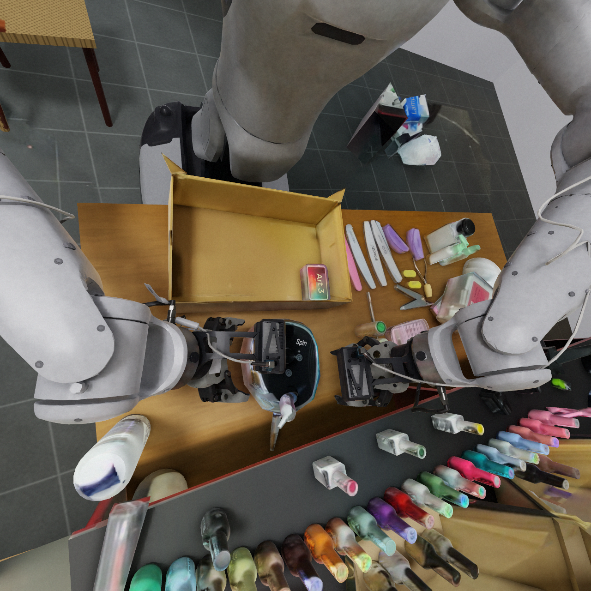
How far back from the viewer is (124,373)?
0.775 ft

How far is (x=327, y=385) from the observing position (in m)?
0.610

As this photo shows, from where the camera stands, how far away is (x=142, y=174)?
1042 millimetres

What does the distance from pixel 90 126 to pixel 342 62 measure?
58.09 inches

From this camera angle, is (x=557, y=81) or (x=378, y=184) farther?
(x=378, y=184)

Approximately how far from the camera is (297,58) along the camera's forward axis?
1.265ft

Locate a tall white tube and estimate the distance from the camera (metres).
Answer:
[106,467], 0.284 metres

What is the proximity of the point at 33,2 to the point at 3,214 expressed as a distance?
1325mm

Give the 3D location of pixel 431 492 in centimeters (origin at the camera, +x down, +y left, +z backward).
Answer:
(29.7, -20.6, -41.8)

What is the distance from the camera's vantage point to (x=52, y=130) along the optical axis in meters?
1.256

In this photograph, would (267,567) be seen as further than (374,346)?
No

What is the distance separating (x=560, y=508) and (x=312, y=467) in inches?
16.14

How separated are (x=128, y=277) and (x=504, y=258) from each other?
112.9cm

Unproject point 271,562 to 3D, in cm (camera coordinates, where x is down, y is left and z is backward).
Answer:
(30.2, 2.7, -31.4)

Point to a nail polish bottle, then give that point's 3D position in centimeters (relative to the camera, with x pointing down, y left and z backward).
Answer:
(334,526), at (30.5, -5.2, -36.7)

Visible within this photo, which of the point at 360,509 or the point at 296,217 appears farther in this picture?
the point at 296,217

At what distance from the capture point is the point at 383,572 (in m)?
0.360

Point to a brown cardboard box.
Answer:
[214, 256]

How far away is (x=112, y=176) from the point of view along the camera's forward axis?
131.1 centimetres

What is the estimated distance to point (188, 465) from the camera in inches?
18.93
